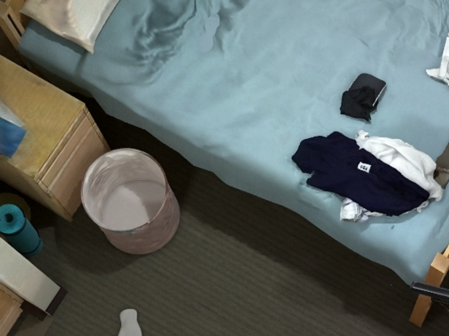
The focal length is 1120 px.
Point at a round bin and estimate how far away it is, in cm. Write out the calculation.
Location: (124, 205)
Opposite edges: (97, 224), (166, 178)
Size in pixels = √((166 - 97)² + (224 - 178)²) = 83 px
True size ≈ 38.3 cm
Depth = focal length · true size / size in pixels = 1120 · 38.3 / 83 = 516.8 cm
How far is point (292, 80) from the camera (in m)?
4.678
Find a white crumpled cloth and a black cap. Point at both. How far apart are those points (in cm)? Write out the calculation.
White crumpled cloth: pixel (400, 150), depth ≈ 442.5 cm
Black cap: pixel (369, 93), depth ≈ 462.8 cm
Offset across the image ≈ 27.7 cm
Depth offset = 462.8 - 442.5 = 20.3 cm
Straight-line distance = √(offset across the image² + depth offset²) = √(27.7² + 20.3²) = 34.3 cm
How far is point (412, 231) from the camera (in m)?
4.494
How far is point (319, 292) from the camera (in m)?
5.274
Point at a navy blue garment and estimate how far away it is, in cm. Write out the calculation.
Location: (350, 162)
Opposite edges: (298, 146), (420, 204)
Size in pixels = √((420 - 298)² + (204 - 146)²) = 135 px
True size ≈ 55.4 cm
Depth = focal length · true size / size in pixels = 1120 · 55.4 / 135 = 459.6 cm
